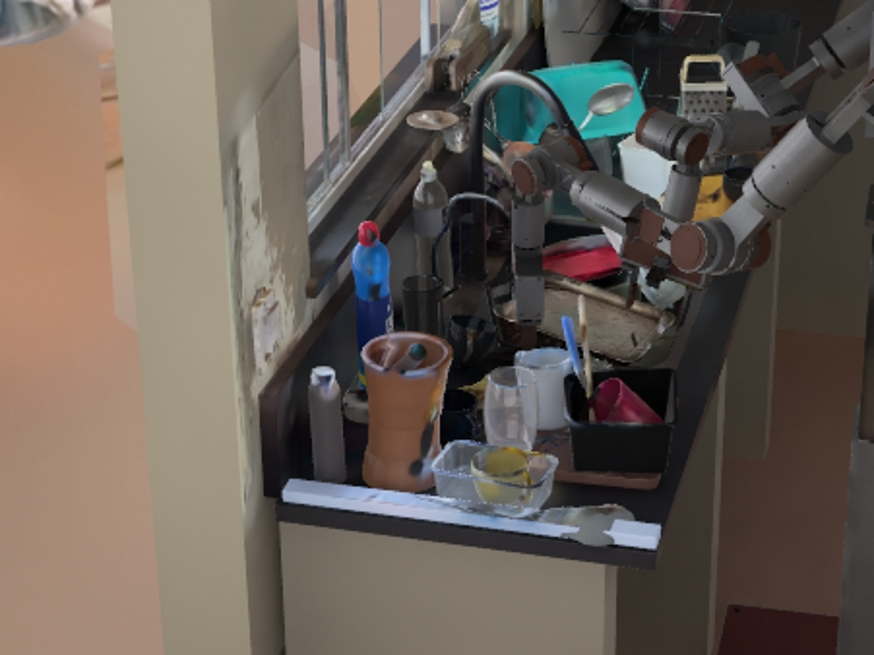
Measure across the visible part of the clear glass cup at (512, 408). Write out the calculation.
Actual span ≈ 7.9 cm
Opposite edges: (484, 408), (538, 408)
Span in the image = 538 − 484 = 54 px
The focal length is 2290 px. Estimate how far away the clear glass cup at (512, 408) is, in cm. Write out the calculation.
Distance = focal length × actual span / span in the image = 2290 × 7.9 / 54 = 335.0 cm
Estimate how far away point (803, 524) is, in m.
5.181
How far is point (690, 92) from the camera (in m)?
4.375
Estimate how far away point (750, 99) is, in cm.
389.2
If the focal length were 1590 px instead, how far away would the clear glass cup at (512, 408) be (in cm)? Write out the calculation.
Distance = focal length × actual span / span in the image = 1590 × 7.9 / 54 = 232.6 cm
